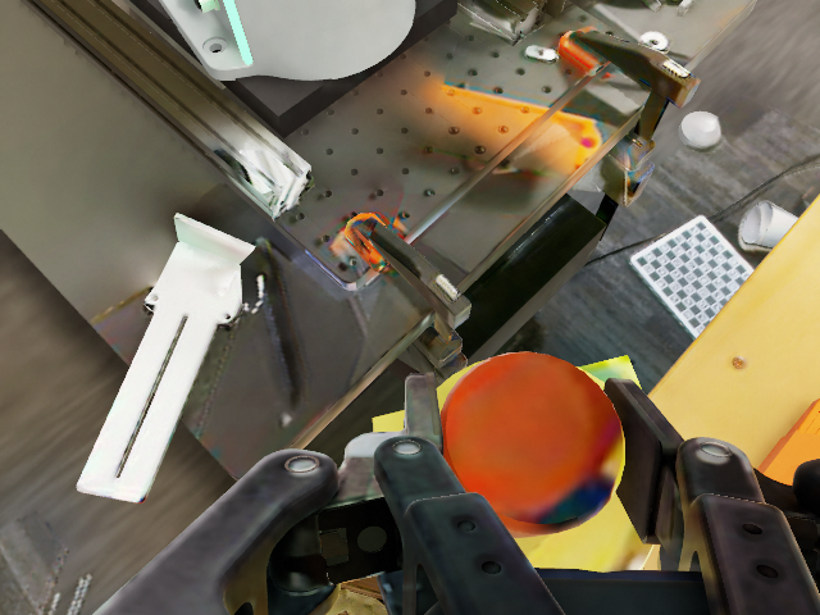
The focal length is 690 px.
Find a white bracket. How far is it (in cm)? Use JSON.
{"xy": [199, 254], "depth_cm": 46.4}
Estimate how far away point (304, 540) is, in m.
0.115
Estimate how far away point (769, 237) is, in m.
1.343
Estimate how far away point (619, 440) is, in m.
0.147
